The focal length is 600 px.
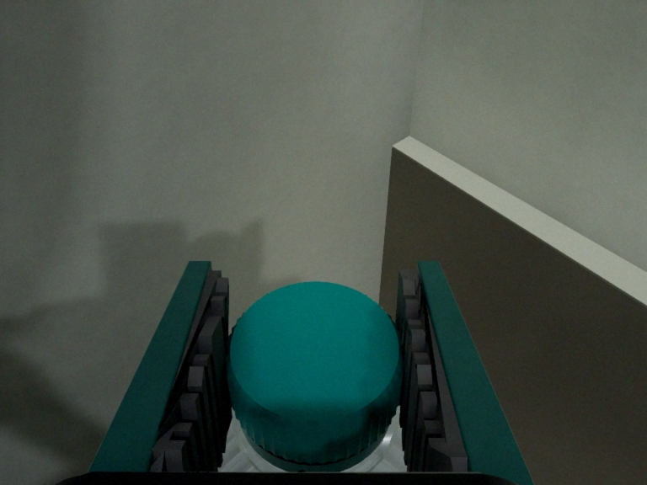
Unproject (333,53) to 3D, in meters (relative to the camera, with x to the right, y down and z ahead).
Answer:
(0.004, -0.079, 0.253)

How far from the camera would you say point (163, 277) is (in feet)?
0.837

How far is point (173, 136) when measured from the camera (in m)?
0.219

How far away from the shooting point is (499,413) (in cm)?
7.7

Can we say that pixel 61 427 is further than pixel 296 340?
Yes

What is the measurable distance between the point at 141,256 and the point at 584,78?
0.613 ft

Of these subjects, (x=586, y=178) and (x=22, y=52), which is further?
(x=586, y=178)

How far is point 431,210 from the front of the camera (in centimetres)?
32.1

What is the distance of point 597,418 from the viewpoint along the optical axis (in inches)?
11.69

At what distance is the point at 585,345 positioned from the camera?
0.918 feet

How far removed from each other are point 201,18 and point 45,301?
4.53 inches

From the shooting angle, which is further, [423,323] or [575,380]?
[575,380]

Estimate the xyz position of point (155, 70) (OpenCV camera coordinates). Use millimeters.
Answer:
(-56, -57, 200)

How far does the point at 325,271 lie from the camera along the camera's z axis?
0.343 meters

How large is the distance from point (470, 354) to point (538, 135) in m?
0.200

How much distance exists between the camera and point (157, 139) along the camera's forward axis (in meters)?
0.215

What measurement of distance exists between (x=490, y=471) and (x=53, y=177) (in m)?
0.172
